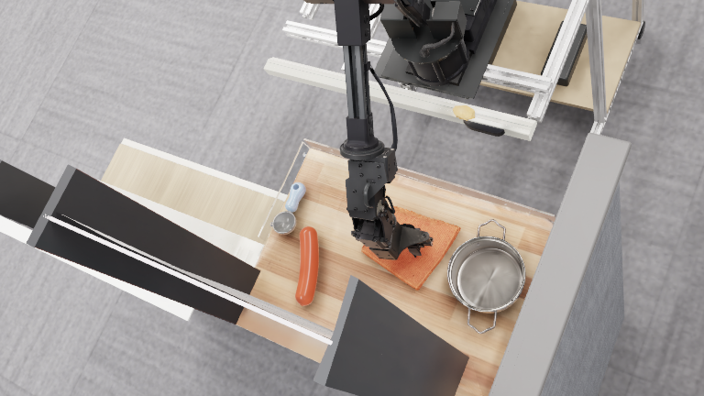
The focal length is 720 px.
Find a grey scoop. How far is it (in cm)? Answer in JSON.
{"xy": [298, 189], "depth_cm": 107.3}
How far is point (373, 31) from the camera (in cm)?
118.6
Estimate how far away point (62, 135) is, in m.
2.143
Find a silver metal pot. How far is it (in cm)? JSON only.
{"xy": [486, 283], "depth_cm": 94.6}
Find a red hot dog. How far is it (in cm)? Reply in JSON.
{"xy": [306, 299], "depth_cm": 100.3}
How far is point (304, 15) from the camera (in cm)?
124.0
